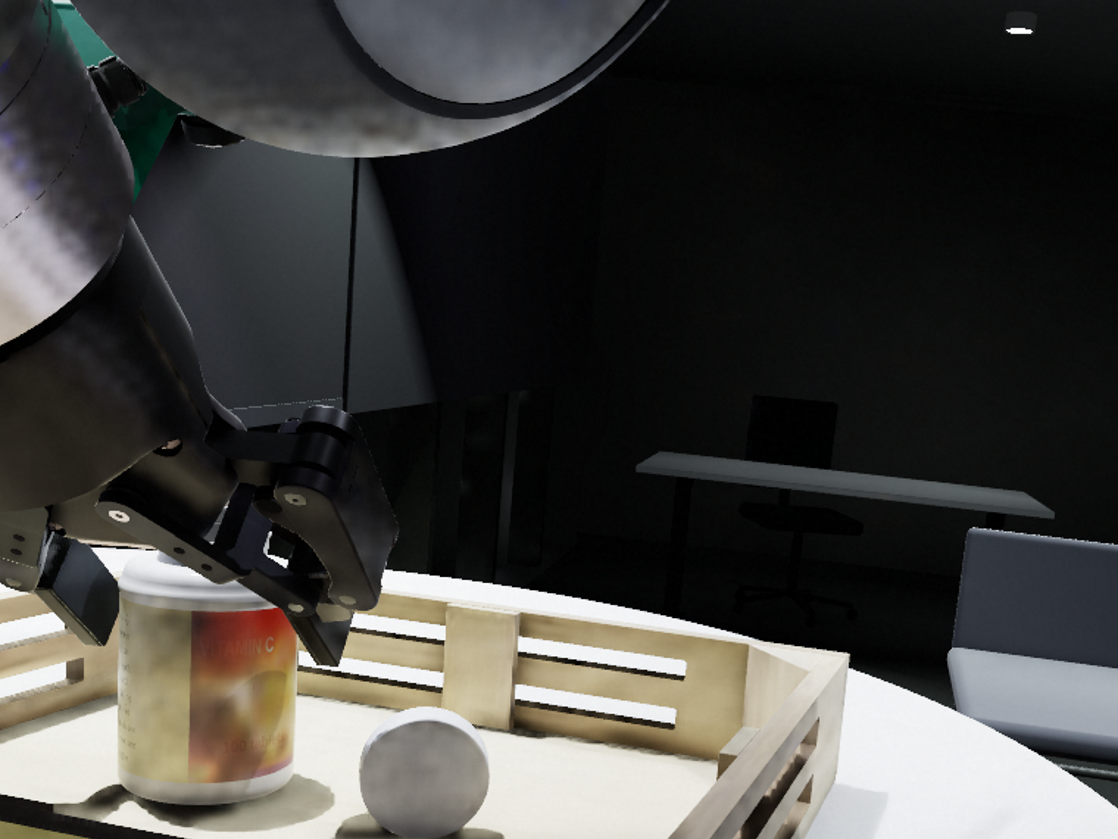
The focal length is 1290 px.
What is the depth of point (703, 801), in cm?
30.8
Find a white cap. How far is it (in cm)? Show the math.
Position in the image: (406, 791)
Opposite edges: (424, 706), (424, 837)
Apparent size = 837 - 706 = 131 px
Physical size ~ 4.0 cm
Depth = focal length * physical size / apparent size = 1290 * 4.0 / 131 = 39.4 cm
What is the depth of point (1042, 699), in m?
1.630
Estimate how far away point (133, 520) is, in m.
0.334
